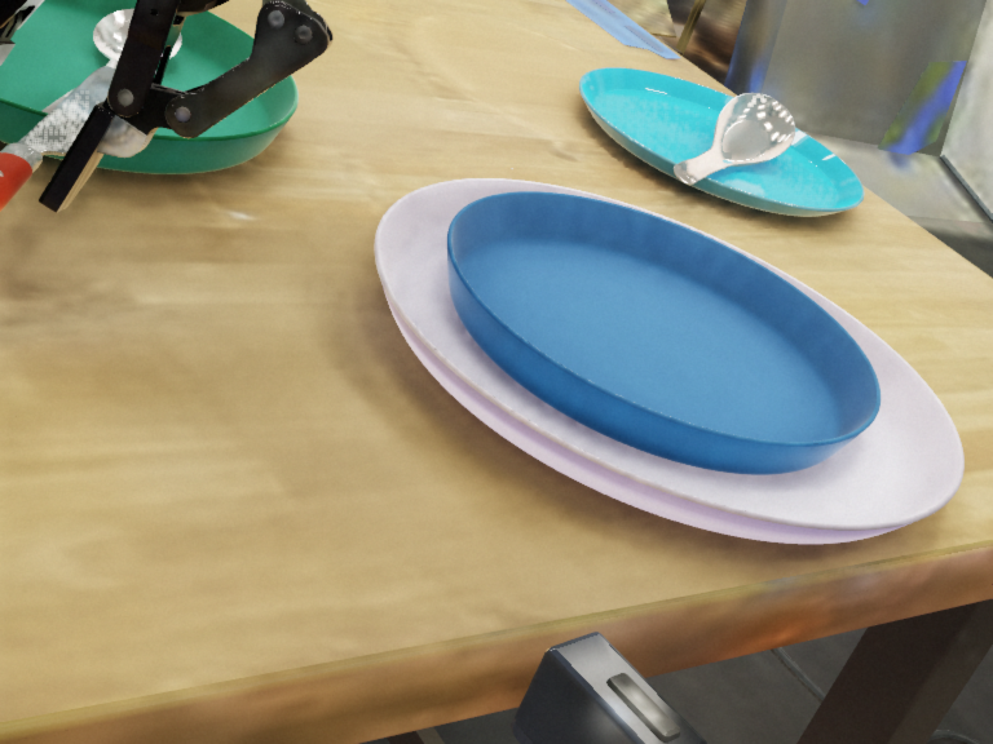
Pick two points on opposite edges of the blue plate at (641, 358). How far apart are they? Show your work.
Actual span ~ 18.3 cm
Edge pixels: (447, 231), (857, 436)
Span in pixels = sqrt((857 - 447)**2 + (436 - 231)**2) = 458 px
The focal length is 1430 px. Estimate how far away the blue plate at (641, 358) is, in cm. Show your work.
Depth = focal length * actual span / span in pixels = 1430 * 18.3 / 458 = 57.1 cm
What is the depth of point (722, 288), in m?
0.65
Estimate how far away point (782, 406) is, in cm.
57.9
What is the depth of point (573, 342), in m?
0.56
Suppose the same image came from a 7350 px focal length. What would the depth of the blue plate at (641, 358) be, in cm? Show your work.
Depth = focal length * actual span / span in pixels = 7350 * 18.3 / 458 = 293.7 cm
